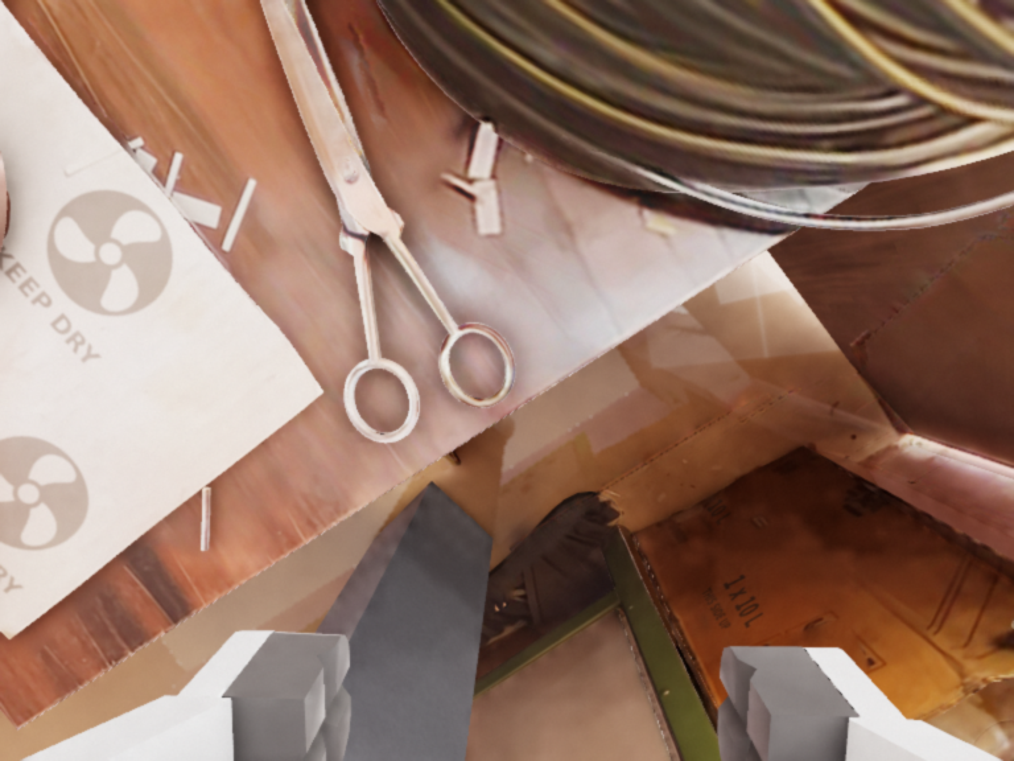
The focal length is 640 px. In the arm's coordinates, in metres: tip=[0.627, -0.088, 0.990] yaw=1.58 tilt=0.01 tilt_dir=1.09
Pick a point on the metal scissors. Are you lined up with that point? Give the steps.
Metal scissors: pixel (296, 35)
Spot straight below the gripper: (524, 335)
Error right in the image ≈ -0.077 m
Error up in the image ≈ 0.139 m
Image right, in the arm's axes = (cos(yaw), sin(yaw)) = (cos(1.58), sin(1.58)) = (-0.009, 1.000)
Image up, in the arm's axes = (-sin(yaw), cos(yaw)) = (-1.000, -0.009)
Move = error right × image right + error up × image up = -0.077 × (-0.009, 1.000) + 0.139 × (-1.000, -0.009) = (-0.138, -0.078) m
Target = tip + move = (0.627, -0.088) + (-0.138, -0.078) = (0.489, -0.166) m
Distance to move = √((-0.138)² + (-0.078)²) = 0.159 m
Lined up (within 0.02 m)? 0.159 ≥ 0.02, so no
